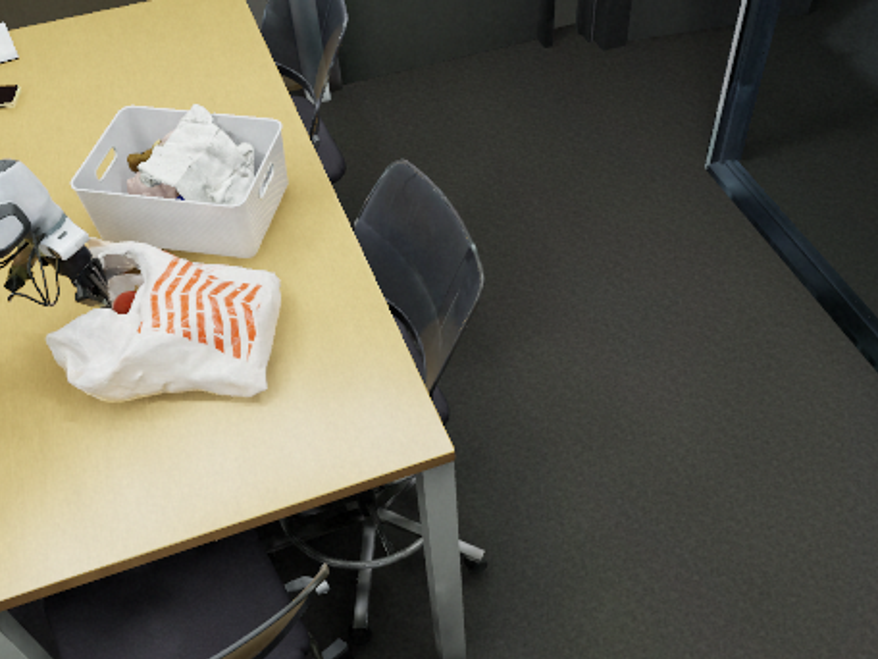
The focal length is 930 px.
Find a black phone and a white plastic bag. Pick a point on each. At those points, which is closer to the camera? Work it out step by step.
Black phone: pixel (6, 95), depth ≈ 238.7 cm
White plastic bag: pixel (180, 328), depth ≈ 173.4 cm
Depths: 173.4 < 238.7
Closer to the camera: white plastic bag
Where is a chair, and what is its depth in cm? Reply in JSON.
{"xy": [199, 640], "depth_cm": 175.1}
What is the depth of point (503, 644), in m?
2.530
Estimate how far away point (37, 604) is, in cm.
262.9
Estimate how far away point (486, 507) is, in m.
2.795
